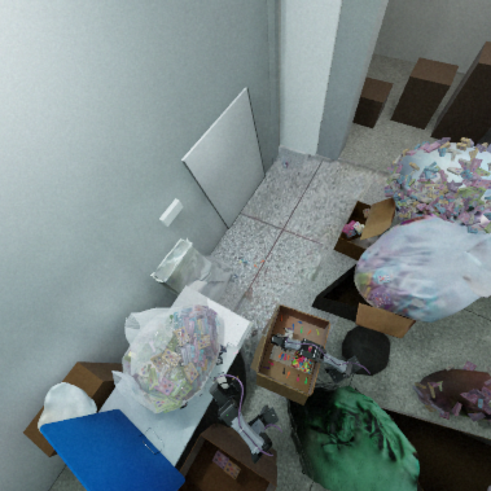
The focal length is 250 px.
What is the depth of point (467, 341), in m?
2.230
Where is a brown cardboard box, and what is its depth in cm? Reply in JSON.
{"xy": [305, 390], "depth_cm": 172.4}
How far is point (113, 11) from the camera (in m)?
1.013
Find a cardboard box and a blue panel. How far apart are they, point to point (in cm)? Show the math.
Cardboard box: pixel (334, 302), depth ≈ 206.6 cm
Blue panel: pixel (112, 441), depth ≈ 128.5 cm
Difference in the image plane ≈ 149.4 cm
Depth difference = 206.6 - 128.5 = 78.1 cm
Straight-line distance = √(difference in the image plane² + depth difference²) = √(149.4² + 78.1²) = 168.6 cm
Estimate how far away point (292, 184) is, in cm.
306.9
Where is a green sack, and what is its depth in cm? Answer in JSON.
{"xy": [358, 464], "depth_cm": 148.9}
